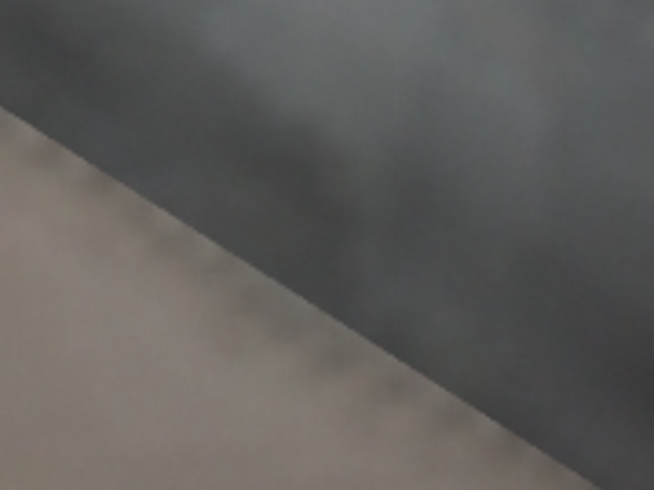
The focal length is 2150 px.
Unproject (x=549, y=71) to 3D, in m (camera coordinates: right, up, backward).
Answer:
(0.038, 0.030, -0.373)

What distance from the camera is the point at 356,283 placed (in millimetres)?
444

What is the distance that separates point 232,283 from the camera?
0.31 metres

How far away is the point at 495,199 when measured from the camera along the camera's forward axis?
0.40m

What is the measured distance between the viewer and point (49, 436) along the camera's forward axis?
29.4 cm

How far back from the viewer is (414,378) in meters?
0.30

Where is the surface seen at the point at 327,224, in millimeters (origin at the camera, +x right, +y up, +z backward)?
(0, 4, -437)

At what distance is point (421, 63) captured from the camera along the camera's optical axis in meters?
0.39

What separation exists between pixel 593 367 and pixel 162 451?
0.14m

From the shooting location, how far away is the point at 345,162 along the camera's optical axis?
0.42 metres

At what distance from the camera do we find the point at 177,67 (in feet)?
1.41

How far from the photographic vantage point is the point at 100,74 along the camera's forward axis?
0.44 metres

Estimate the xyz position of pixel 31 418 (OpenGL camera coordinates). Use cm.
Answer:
(-4.1, -2.4, -29.5)
